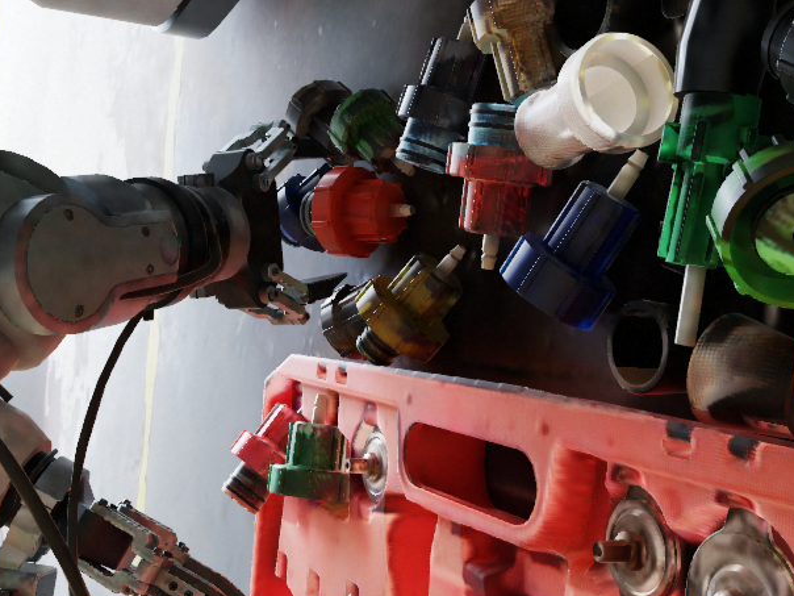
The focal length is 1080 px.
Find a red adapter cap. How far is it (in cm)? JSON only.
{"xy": [351, 198], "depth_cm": 70.4}
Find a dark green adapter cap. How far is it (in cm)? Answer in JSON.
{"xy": [354, 126], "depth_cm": 71.8}
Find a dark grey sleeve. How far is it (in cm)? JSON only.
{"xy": [756, 358], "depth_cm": 38.9}
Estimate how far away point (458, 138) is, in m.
0.66
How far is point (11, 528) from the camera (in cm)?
63.8
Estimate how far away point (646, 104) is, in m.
0.50
